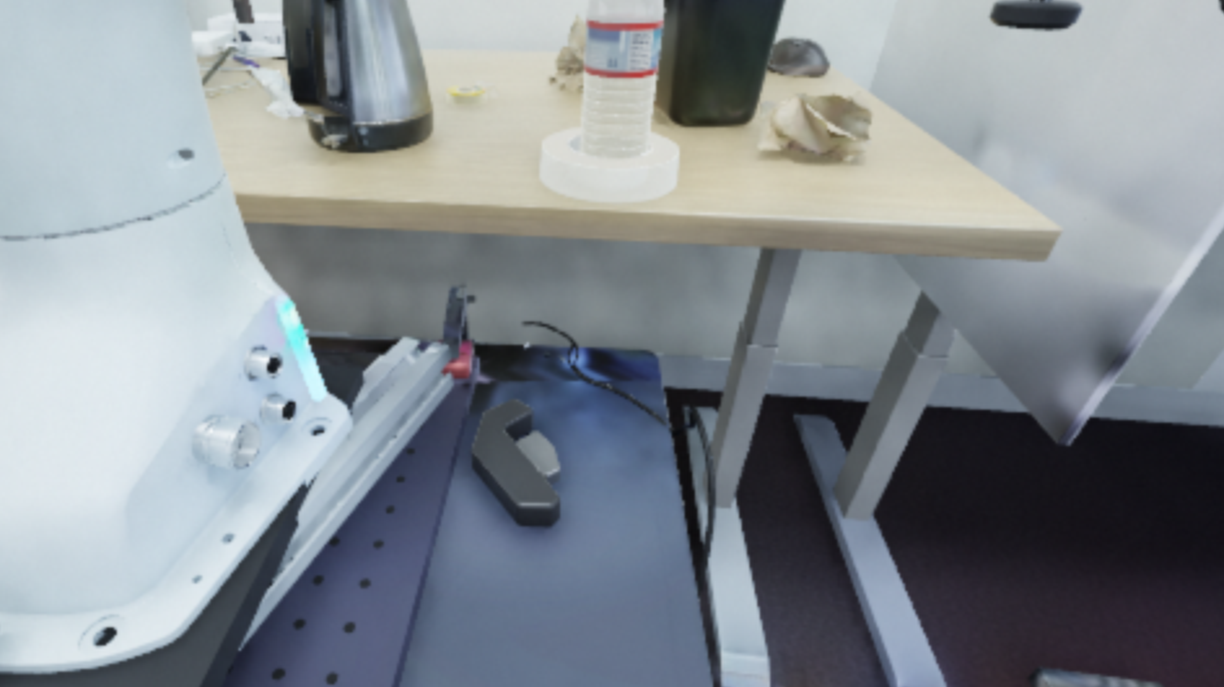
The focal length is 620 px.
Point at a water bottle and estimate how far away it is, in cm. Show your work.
Location: (631, 34)
Edge pixels: (583, 52), (658, 56)
Span in the image = √((658 - 583)² + (56 - 52)²) = 75 px
Actual span ≈ 6.2 cm
Distance from the camera = focal length · actual span / span in the image = 620 · 6.2 / 75 = 51.3 cm
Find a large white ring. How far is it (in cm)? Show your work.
Location: (608, 185)
Edge pixels: (539, 161), (676, 171)
Span in the image = √((676 - 539)² + (171 - 161)²) = 137 px
Actual span ≈ 12.3 cm
Distance from the camera = focal length · actual span / span in the image = 620 · 12.3 / 137 = 55.7 cm
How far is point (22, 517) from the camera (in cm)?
23.2
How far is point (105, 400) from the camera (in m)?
0.25
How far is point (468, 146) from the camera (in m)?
0.67
